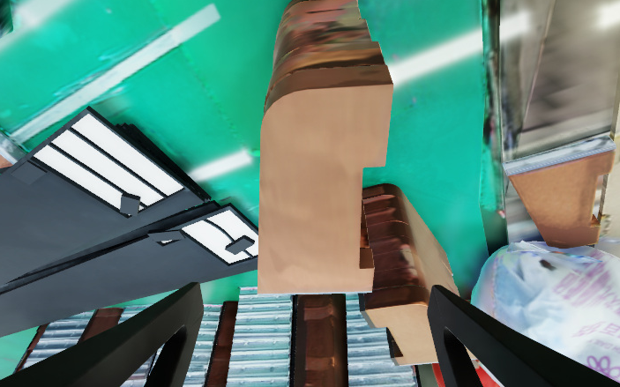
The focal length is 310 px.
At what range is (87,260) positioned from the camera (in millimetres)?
394

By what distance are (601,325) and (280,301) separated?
1.195ft

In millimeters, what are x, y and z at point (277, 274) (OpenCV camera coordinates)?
(-20, 51, 199)

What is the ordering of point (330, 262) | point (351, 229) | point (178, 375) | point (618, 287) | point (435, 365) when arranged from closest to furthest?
point (178, 375) < point (351, 229) < point (330, 262) < point (618, 287) < point (435, 365)

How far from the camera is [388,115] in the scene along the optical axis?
113 millimetres

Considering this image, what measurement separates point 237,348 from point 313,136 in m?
0.389

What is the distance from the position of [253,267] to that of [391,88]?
0.342m

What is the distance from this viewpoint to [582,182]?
0.277m

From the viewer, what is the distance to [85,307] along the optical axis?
0.494 m

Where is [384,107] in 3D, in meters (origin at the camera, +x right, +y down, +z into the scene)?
(0.027, -0.031, 0.111)

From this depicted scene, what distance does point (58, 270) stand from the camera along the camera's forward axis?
16.54 inches

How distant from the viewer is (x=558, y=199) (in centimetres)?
29.6

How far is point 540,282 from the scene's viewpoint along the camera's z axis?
30.2 cm

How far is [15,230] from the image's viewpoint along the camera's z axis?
0.342m

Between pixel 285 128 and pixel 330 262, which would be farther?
pixel 330 262

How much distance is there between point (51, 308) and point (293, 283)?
503 mm
